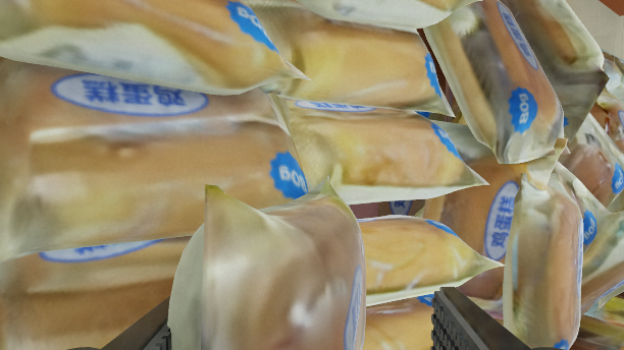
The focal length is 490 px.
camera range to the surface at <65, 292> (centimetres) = 17.4
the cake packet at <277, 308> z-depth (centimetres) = 10.5
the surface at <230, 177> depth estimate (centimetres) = 20.1
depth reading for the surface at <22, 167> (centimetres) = 16.8
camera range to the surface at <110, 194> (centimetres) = 17.6
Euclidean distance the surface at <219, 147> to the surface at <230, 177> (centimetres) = 1.4
